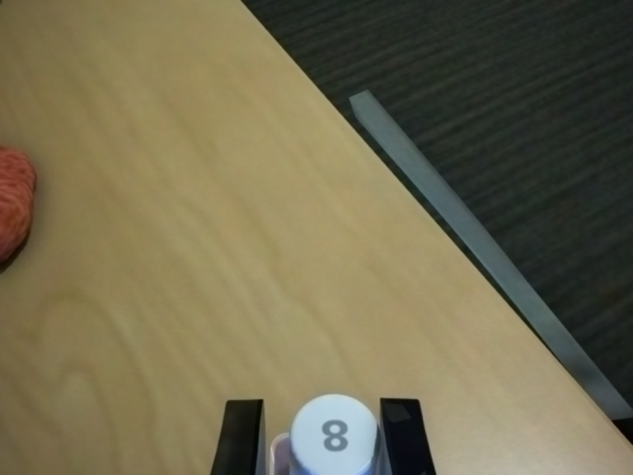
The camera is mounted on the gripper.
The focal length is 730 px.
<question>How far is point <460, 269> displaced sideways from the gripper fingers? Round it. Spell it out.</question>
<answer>right by five centimetres</answer>
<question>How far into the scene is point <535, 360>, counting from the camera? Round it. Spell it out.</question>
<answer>twenty-two centimetres</answer>
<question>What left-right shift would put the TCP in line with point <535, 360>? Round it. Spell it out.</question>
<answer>right by six centimetres</answer>
